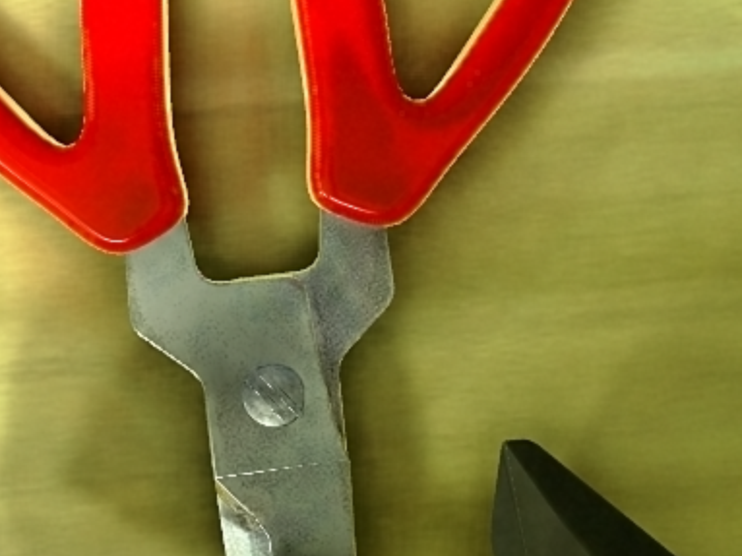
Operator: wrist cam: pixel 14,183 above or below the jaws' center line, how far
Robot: According to the wrist camera, pixel 14,183 sits relative to the claw's center line at 0.027 m up.
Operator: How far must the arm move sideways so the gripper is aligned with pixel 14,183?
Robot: Seen from the wrist camera, pixel 14,183 is offset from the fingertips by 0.023 m left.
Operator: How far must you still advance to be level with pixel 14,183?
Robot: The along-axis distance from the fingertips to pixel 14,183 works out to 0.017 m.
